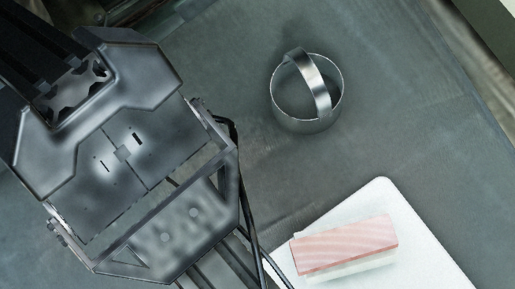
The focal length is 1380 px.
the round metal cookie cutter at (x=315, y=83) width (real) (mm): 59
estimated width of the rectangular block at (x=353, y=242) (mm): 26
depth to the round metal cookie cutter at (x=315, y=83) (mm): 1007
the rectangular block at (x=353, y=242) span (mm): 76
